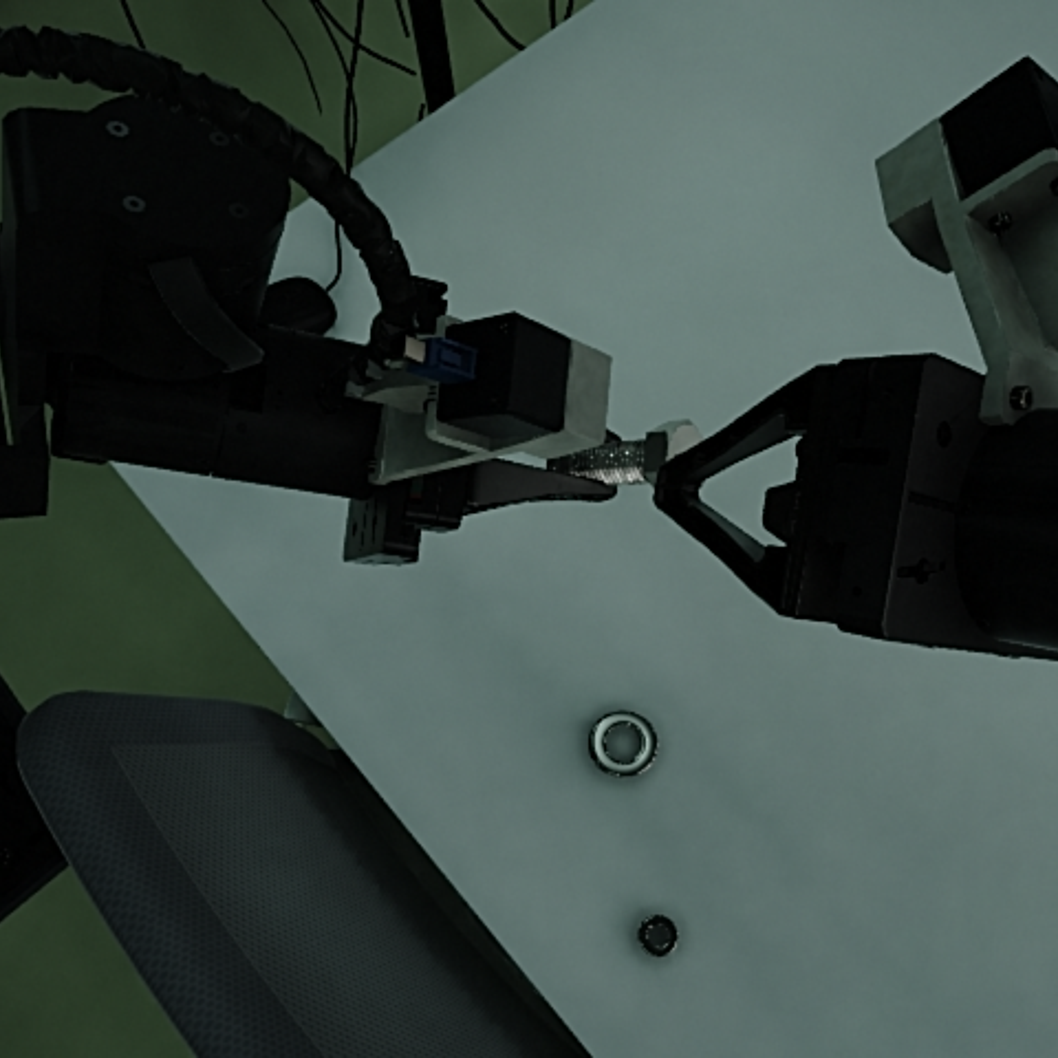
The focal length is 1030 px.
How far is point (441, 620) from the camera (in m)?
0.596
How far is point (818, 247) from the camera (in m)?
0.688
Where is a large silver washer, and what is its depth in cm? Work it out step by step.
Position in the image: (620, 717)
Endpoints: (624, 712), (624, 778)
Span in the image = 778 - 712 = 66 px
Physical span ~ 3.5 cm
Distance = focal length * physical span / span in the image = 1030 * 3.5 / 66 = 54.6 cm
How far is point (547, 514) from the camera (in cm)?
61.9
